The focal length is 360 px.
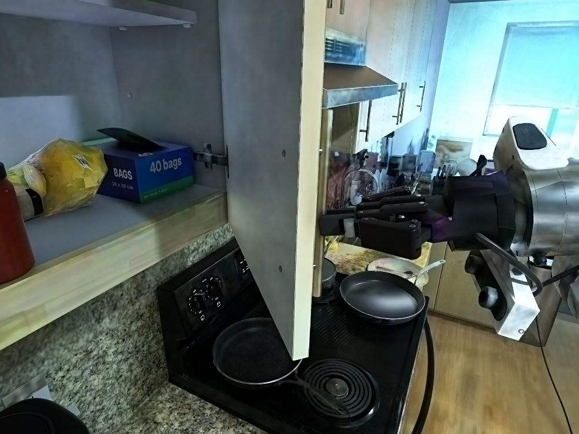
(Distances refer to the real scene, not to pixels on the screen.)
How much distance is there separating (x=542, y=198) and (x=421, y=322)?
1.087 m

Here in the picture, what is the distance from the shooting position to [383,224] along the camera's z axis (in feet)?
1.039

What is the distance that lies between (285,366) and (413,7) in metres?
1.821

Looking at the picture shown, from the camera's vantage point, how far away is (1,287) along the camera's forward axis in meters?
0.380

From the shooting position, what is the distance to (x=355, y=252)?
188.2 cm

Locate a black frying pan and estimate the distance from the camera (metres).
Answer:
[400,294], 1.415 metres

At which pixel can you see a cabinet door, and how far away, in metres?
(290, 246), 0.346 metres

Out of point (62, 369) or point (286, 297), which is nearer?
point (286, 297)

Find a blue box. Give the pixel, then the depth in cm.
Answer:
(125, 160), 60.3 cm

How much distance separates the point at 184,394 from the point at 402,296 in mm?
858

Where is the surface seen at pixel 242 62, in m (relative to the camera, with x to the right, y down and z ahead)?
(-0.061, -0.201, 0.460)

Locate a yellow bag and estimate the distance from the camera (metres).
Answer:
(62, 183), 0.534 metres

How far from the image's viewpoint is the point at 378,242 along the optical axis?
1.062 ft

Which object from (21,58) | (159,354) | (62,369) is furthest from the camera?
(159,354)

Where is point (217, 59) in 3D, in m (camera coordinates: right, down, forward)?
(-0.125, -0.274, 0.619)

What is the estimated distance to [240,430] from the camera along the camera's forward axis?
3.074ft

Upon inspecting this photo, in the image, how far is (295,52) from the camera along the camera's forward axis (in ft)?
0.931

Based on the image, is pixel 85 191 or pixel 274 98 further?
pixel 85 191

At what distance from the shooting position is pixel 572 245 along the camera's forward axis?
0.961 ft

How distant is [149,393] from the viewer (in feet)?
3.375

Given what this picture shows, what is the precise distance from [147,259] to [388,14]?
54.70 inches
